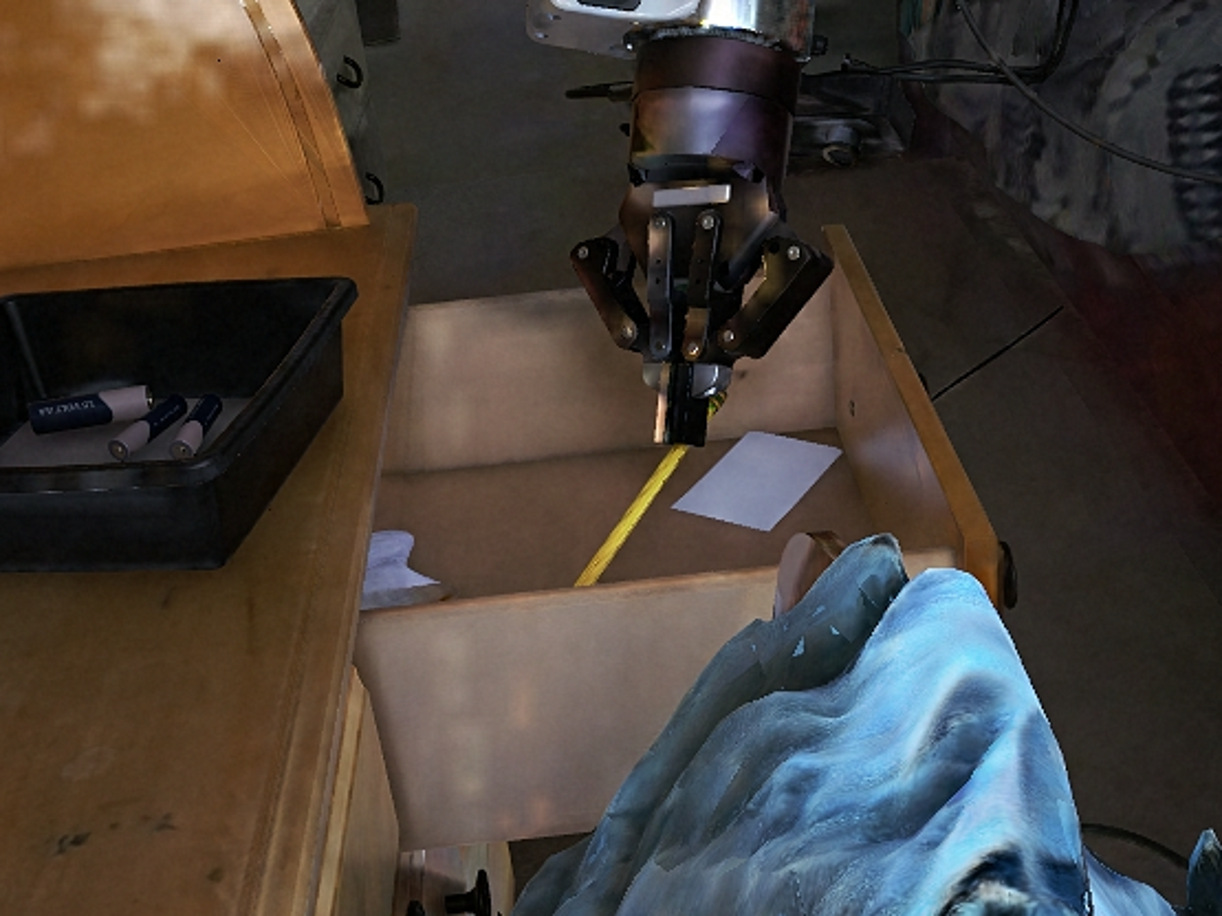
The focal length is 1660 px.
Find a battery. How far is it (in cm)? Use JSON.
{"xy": [91, 417], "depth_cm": 70.7}
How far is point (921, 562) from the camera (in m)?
0.660
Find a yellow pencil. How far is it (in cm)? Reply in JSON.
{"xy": [677, 454], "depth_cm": 77.1}
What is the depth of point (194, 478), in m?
0.565
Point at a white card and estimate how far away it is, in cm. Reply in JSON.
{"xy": [784, 467], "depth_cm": 94.6}
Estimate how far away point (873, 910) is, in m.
0.336
